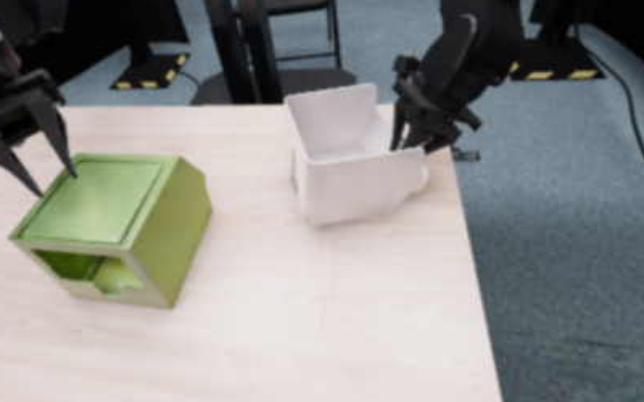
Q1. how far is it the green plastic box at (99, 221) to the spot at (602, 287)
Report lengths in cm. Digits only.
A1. 118.2

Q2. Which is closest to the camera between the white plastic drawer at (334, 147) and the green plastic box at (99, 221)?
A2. green plastic box

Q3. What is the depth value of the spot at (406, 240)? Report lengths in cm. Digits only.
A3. 47.8

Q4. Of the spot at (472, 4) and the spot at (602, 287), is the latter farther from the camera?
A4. yes

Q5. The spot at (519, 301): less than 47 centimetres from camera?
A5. no

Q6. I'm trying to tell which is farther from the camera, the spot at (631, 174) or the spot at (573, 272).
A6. spot at (631, 174)

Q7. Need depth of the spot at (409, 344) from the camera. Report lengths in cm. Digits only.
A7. 40.8

